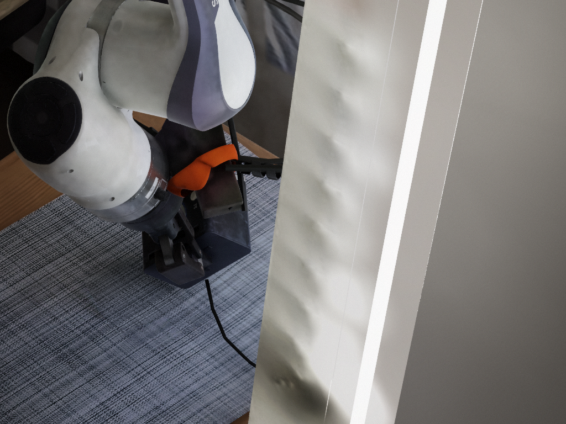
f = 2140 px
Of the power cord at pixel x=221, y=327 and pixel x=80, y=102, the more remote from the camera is the power cord at pixel x=221, y=327.
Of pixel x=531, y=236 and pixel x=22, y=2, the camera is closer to pixel x=531, y=236.
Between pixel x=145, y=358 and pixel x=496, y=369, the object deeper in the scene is pixel x=145, y=358.
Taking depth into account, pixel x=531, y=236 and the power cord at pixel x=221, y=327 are 67 cm apart.
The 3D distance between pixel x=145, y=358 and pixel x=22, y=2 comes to 47 cm.
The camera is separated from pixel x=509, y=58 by 137 cm.
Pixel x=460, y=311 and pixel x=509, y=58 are 23 cm apart.
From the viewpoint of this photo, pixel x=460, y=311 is 153 cm away.
